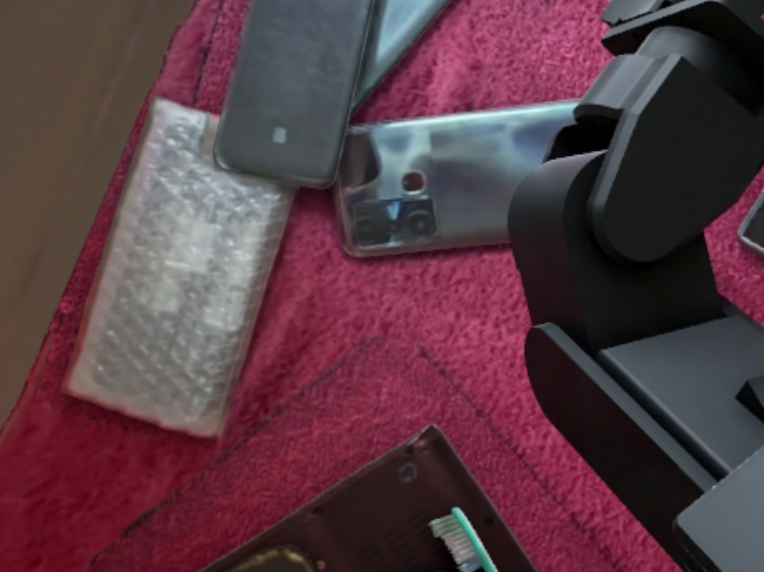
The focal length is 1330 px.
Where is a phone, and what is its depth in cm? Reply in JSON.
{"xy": [270, 78], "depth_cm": 75.0}
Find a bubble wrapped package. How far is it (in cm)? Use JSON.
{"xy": [182, 371], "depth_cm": 72.4}
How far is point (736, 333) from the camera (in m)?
0.504
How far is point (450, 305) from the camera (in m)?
0.725
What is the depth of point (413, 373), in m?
0.719
